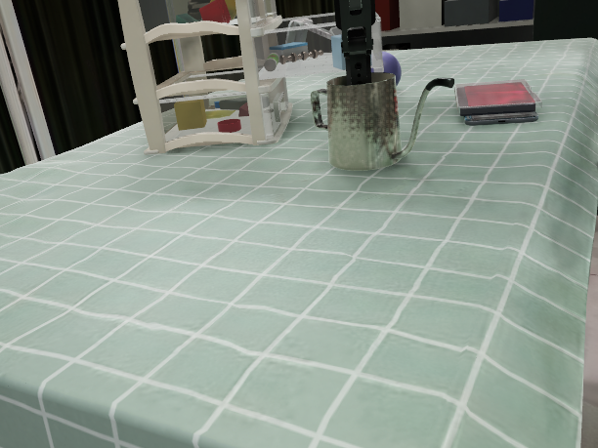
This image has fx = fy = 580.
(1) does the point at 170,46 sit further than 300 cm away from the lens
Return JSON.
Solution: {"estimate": false}
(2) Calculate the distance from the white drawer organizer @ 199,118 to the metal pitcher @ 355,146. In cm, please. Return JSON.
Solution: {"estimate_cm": 22.7}
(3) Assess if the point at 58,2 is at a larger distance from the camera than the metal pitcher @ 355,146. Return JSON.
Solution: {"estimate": true}
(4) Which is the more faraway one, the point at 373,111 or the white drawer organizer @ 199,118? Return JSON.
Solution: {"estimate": "white drawer organizer @ 199,118"}
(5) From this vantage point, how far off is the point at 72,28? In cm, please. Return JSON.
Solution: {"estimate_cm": 113.0}
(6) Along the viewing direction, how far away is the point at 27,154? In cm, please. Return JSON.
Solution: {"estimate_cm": 105.4}
